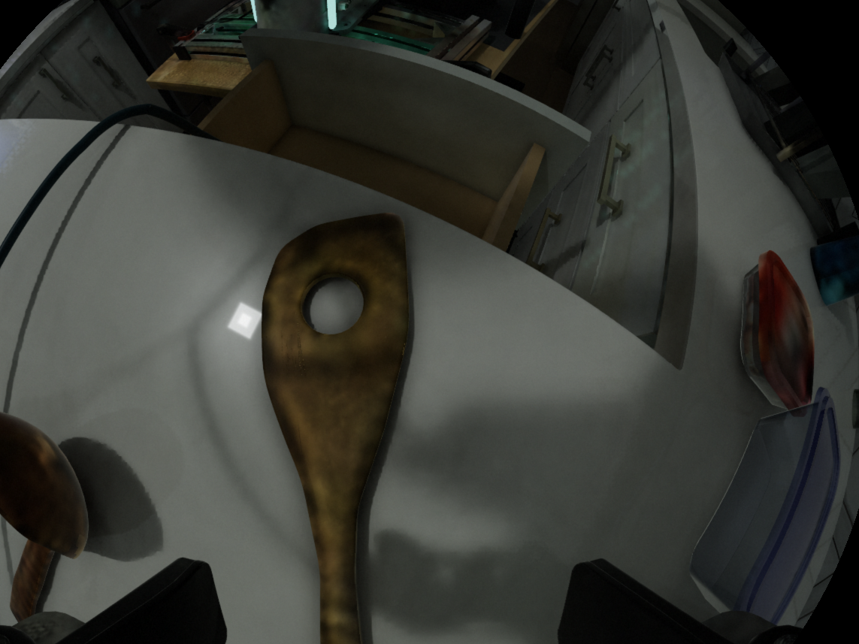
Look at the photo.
How far is the brown wooden ladle from where the fingertips are? Tell me briefly.

Distance is 13.7 centimeters.

What's the hand-relative offset to the wooden turner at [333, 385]? Use a full sentence.

Go 2.2 centimeters to the left, 4.6 centimeters up and 6.3 centimeters forward.

Tell me the end-effector-frame translation to the dark teal cable at [91, 137]. Reply in plain English.

Estimate: 19.8 centimeters to the left, 20.3 centimeters up and 4.6 centimeters forward.

